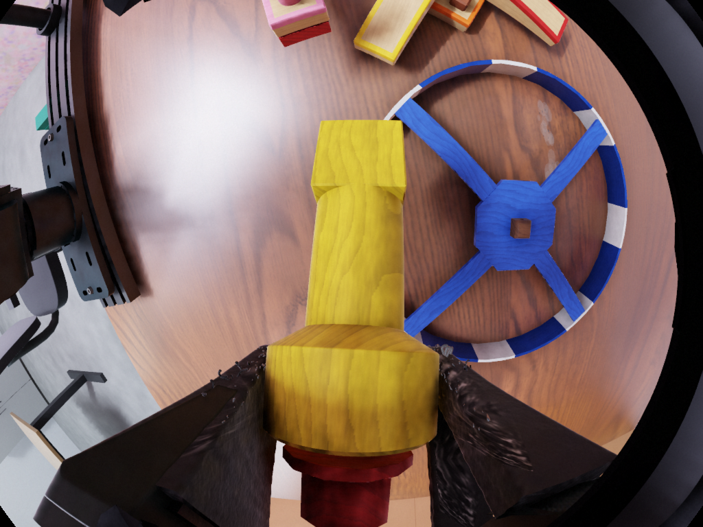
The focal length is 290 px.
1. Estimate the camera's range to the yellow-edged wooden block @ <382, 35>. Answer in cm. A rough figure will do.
Roughly 15 centimetres
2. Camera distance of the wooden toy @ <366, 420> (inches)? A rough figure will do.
Roughly 2 inches
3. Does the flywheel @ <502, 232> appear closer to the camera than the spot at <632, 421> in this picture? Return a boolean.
True
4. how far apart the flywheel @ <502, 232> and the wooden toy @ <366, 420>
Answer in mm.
Roughly 188 millimetres
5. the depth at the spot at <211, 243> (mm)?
Roughly 248 millimetres
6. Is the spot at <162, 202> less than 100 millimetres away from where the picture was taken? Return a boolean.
False
